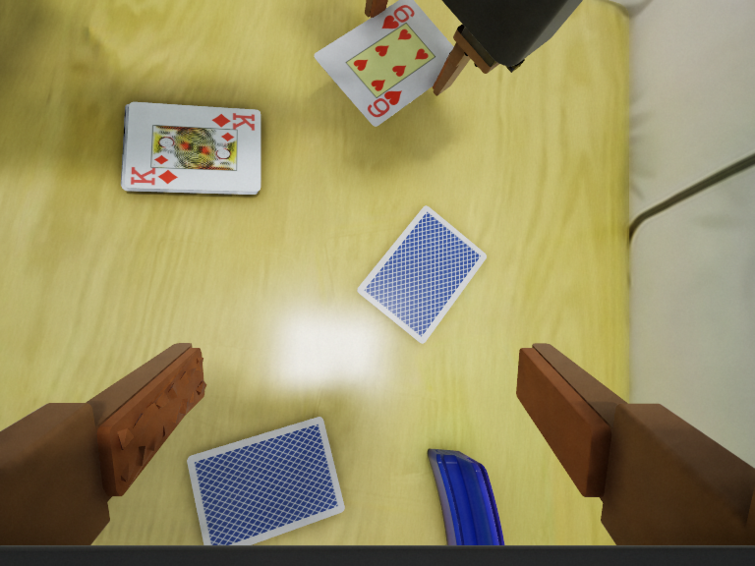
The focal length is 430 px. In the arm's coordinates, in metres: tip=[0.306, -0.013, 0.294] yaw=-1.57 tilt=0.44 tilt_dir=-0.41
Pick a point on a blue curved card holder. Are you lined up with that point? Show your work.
Blue curved card holder: pixel (467, 486)
Going straight down, the gripper lands at: (316, 364)
Offset right in the picture ~ 0.095 m
Offset up in the picture ~ -0.075 m
Picture right, in the arm's axes = (cos(yaw), sin(yaw)) = (cos(-1.57), sin(-1.57)) = (0.001, -1.000)
Picture up, in the arm's axes = (-sin(yaw), cos(yaw)) = (1.000, 0.001)
Move = offset right * picture right + offset up * picture up = 0.095 * (0.001, -1.000) + (-0.075) * (1.000, 0.001) = (-0.075, -0.095) m
New position = tip + move = (0.306, -0.013) + (-0.075, -0.095) = (0.231, -0.108) m
Length of the move = sqrt((-0.075)**2 + (-0.095)**2) = 0.121 m
Lined up (within 0.02 m)? 0.121 >= 0.02, so no
